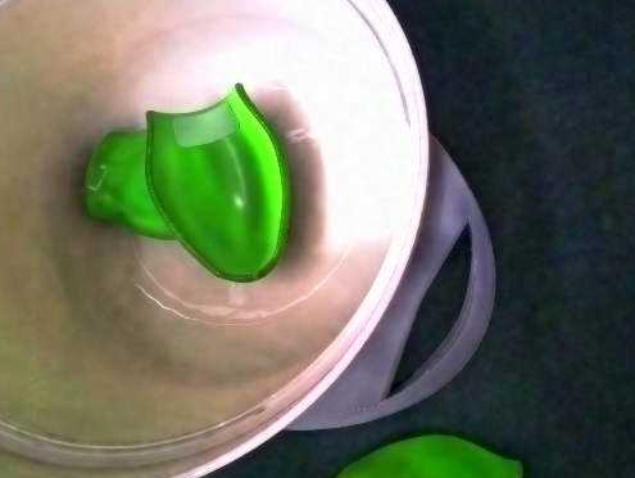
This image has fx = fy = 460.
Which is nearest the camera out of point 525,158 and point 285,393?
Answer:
point 285,393
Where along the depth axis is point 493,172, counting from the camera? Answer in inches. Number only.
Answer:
5.3
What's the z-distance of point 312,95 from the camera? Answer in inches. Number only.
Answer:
5.8
